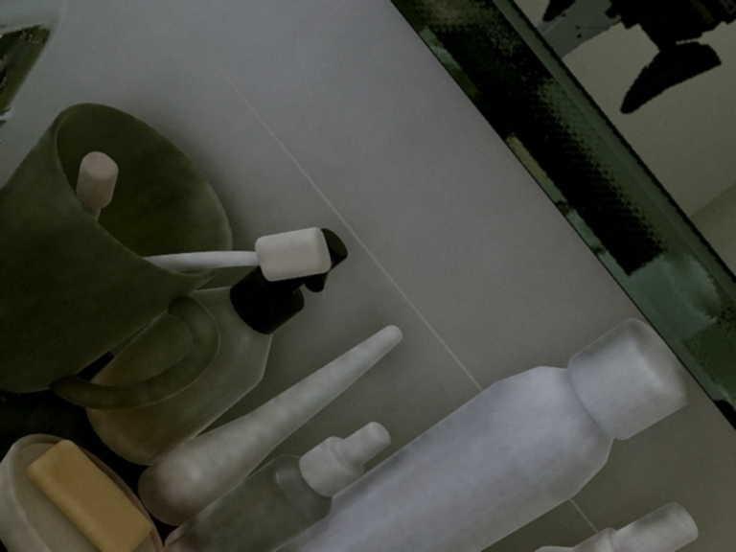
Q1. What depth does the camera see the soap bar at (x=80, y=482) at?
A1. 42.0 centimeters

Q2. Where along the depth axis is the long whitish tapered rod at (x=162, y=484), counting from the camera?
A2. 46.6 centimeters

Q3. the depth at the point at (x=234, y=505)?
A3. 44.4 centimeters

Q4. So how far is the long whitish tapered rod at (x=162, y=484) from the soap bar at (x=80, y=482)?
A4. 5.3 centimeters

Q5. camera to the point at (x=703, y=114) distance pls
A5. 41.0 centimeters

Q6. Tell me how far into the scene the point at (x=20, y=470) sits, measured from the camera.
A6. 41.1 centimeters

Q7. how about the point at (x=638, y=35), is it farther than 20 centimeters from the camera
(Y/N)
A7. Y

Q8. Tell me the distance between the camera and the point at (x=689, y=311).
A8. 42.3 centimeters

